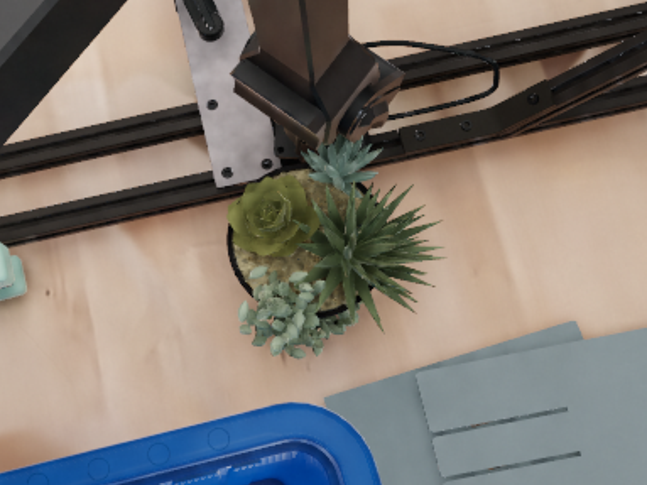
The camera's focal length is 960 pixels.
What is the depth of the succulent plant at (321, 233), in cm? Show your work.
Actual span ~ 11.3 cm
Opposite edges: (290, 165), (358, 313)
Apparent span = sqrt((358 - 290)**2 + (313 - 165)**2) = 163 px
Distance = focal length * actual span / apparent span = 960 * 11.3 / 163 = 66.6 cm
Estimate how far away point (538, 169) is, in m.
0.712
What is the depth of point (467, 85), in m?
0.734
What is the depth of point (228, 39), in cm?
73.3
